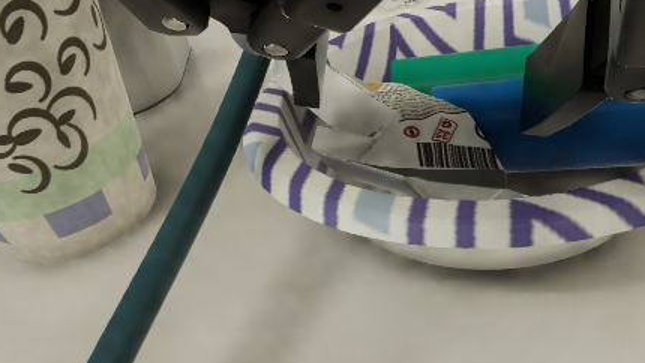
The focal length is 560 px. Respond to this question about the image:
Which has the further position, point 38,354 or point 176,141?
point 176,141

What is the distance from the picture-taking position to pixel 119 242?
0.654 ft

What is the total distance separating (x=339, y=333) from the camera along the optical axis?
14.6cm

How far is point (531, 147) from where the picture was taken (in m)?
0.166

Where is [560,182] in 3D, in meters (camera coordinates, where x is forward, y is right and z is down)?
(0.177, 0.076, 0.000)

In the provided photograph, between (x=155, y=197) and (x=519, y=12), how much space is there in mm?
159

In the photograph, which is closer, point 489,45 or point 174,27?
point 174,27

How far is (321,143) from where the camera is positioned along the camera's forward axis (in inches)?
5.83

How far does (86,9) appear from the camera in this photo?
172 millimetres

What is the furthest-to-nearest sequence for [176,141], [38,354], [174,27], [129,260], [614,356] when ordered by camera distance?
[176,141] → [129,260] → [38,354] → [614,356] → [174,27]

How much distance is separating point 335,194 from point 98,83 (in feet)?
0.312

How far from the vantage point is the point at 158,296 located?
0.113 meters

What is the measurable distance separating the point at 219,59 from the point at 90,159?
0.555 feet

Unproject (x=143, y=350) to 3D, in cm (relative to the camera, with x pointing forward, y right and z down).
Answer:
(15.4, -5.0, 4.7)

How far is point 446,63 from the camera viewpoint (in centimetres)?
19.7

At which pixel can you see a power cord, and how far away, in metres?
[126,342], 0.107 metres

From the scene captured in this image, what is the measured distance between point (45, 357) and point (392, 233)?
0.111 m

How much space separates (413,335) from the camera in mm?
141
